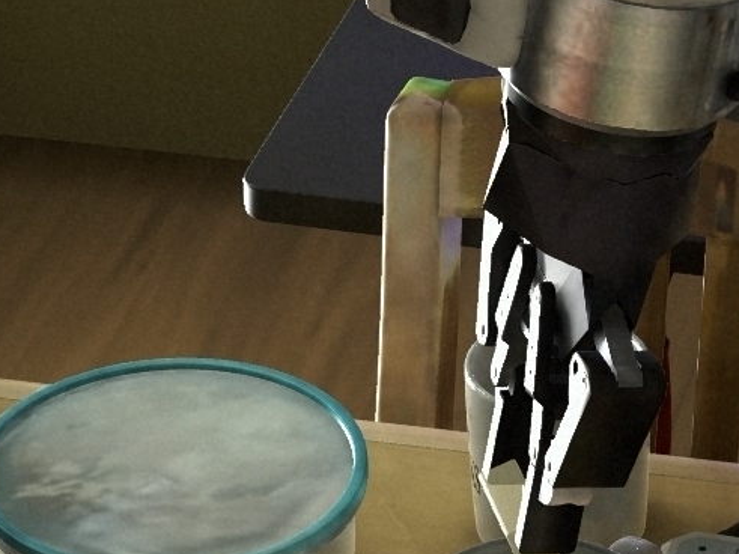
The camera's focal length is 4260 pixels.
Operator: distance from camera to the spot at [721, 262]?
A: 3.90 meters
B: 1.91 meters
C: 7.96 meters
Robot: B
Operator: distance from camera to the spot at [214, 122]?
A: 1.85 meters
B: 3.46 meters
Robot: B
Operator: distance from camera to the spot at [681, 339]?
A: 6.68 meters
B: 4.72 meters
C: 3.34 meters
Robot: C
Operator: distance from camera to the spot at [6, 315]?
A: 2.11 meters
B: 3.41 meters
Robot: B
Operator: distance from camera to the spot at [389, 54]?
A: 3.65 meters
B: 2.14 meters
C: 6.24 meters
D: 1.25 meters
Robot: B
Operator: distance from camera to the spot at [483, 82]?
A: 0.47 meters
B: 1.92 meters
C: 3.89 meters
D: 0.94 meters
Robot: B
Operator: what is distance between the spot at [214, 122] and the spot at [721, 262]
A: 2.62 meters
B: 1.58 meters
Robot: B
